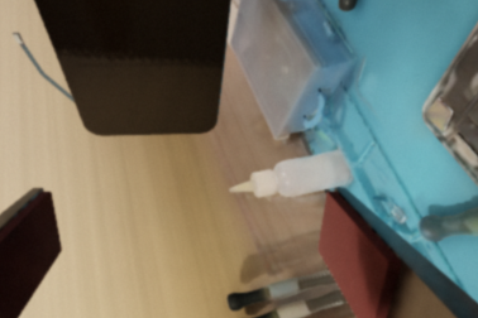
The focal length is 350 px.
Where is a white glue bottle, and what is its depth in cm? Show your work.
Position in the image: (301, 169)
Edge pixels: (307, 156), (315, 191)
Size in the image = √((315 - 307)² + (191 - 156)²) = 36 px
Real size ≈ 3.5 cm
Distance = focal length · real size / size in the image = 350 · 3.5 / 36 = 34.0 cm
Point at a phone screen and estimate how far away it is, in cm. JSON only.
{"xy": [116, 20], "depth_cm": 14.6}
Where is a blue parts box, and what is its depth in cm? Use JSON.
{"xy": [330, 56], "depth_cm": 30.1}
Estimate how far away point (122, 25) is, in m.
0.148
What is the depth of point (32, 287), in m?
0.104
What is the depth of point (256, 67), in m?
0.411
